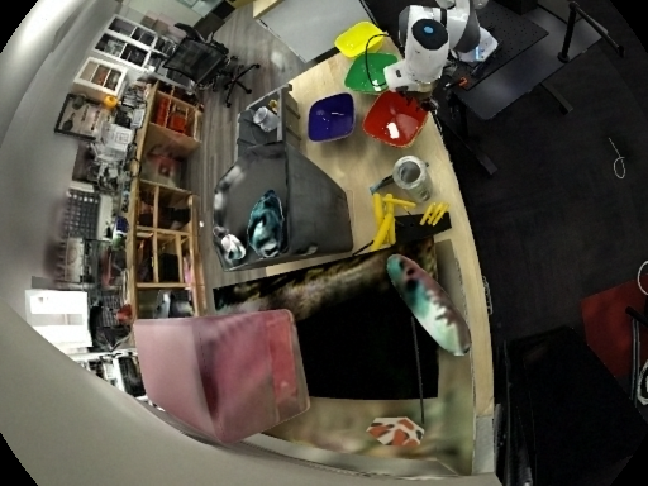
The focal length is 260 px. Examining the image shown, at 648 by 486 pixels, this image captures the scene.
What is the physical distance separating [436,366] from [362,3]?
8.229 feet

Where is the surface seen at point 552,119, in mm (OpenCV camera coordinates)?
(1555, -840, 1124)

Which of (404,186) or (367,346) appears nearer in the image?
(367,346)

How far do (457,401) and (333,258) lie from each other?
632 millimetres

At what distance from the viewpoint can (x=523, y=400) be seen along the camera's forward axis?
1.095 m

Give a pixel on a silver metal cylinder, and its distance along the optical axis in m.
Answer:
[405, 168], 0.690 m

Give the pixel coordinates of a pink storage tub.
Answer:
[208,360]

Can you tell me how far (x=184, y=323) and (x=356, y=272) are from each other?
35.2cm

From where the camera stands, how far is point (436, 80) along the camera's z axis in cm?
45.1

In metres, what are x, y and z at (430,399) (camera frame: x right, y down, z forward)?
(0.208, 0.304, 0.410)

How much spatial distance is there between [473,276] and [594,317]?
1298mm

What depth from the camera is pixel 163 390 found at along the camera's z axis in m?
0.471

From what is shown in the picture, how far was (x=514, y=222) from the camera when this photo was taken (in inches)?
50.57

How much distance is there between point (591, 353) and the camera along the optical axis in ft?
2.779

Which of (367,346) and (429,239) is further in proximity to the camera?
(367,346)

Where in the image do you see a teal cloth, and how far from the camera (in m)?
[260, 232], 0.627 m

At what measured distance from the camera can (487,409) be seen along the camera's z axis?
0.580 meters

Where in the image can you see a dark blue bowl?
(324, 112)

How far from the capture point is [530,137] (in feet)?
4.010

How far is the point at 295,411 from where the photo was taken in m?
0.487

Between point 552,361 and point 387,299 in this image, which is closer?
point 387,299
